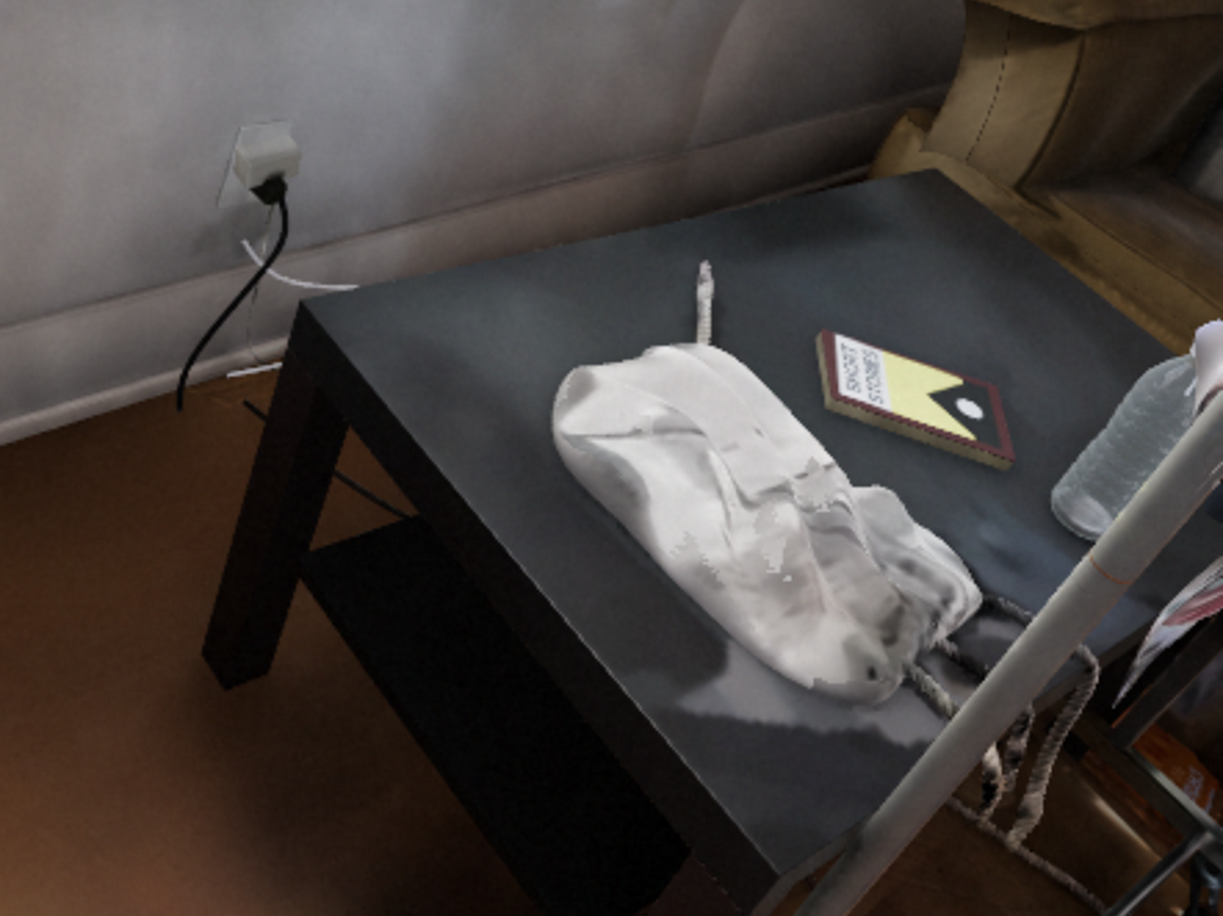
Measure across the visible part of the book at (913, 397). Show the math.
Real size: about 18.0 cm
Endpoints: (819, 365), (1006, 430)
Size in the image = sqrt((1006 - 819)^2 + (430 - 365)^2) = 198 px
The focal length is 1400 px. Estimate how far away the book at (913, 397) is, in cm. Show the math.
Distance = focal length * real size / size in the image = 1400 * 18.0 / 198 = 127.3 cm
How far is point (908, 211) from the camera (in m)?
1.568
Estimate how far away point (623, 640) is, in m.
0.938
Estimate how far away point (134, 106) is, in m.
1.343
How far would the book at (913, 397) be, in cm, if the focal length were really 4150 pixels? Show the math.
Distance = focal length * real size / size in the image = 4150 * 18.0 / 198 = 377.3 cm
